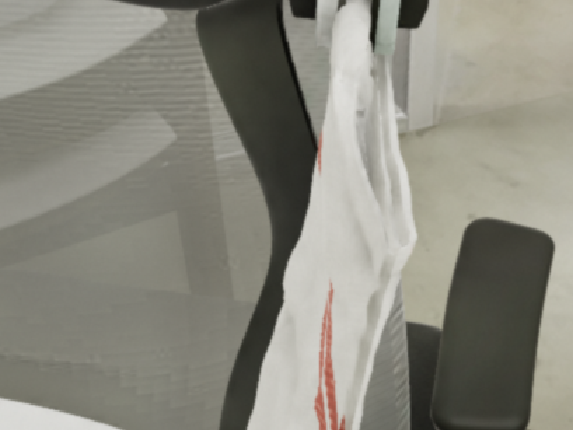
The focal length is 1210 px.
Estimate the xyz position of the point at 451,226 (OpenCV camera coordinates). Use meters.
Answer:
(0.269, 0.018, 1.966)

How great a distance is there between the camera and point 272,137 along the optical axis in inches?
18.86

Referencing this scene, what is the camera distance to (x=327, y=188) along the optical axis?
0.277 m

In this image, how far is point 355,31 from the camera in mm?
269

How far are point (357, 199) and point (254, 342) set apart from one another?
13.25 inches

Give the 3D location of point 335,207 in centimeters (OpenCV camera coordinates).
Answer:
(1.1, -0.2, 27.1)

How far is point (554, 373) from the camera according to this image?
170.2 centimetres

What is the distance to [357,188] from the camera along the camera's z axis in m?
0.262

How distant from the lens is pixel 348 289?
26.2 centimetres

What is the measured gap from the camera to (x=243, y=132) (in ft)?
1.576

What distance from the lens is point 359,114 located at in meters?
0.275

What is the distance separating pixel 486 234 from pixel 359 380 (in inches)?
27.72

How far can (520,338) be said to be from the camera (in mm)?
866

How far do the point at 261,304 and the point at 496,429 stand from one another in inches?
11.49

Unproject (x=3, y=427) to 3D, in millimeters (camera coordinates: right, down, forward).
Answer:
(-149, 112, 649)
